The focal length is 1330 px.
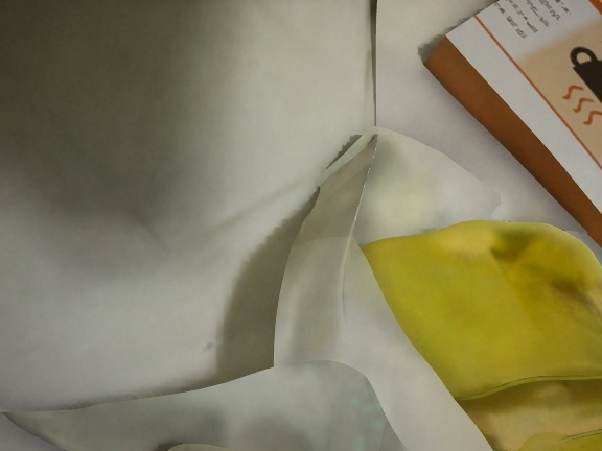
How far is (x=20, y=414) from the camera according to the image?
0.468 m

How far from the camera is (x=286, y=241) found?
529 millimetres

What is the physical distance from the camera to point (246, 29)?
585 millimetres

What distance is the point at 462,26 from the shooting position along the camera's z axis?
55.0 cm

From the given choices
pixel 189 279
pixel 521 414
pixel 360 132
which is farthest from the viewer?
pixel 360 132

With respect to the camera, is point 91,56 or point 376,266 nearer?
point 376,266

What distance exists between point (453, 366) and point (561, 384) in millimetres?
39

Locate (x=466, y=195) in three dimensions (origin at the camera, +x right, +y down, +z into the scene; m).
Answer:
(0.068, -0.012, 0.540)

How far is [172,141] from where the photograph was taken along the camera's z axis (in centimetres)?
55.2

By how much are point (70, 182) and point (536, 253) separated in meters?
0.191

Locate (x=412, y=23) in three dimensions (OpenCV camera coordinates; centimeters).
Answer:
(4.9, -8.9, 58.2)

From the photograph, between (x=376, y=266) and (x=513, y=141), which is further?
(x=513, y=141)

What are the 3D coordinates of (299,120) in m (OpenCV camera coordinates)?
(-0.001, -0.044, 0.560)

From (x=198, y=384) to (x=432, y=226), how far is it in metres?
0.114

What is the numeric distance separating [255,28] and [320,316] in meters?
0.189

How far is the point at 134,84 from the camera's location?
56.6cm

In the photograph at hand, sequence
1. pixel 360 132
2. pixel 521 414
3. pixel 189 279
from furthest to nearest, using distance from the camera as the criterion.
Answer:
1. pixel 360 132
2. pixel 189 279
3. pixel 521 414

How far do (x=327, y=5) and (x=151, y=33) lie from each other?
80 millimetres

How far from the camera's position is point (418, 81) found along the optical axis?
1.871 feet

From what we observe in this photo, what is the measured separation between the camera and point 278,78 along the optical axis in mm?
571

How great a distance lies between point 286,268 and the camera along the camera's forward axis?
461 millimetres

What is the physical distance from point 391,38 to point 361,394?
0.666 ft
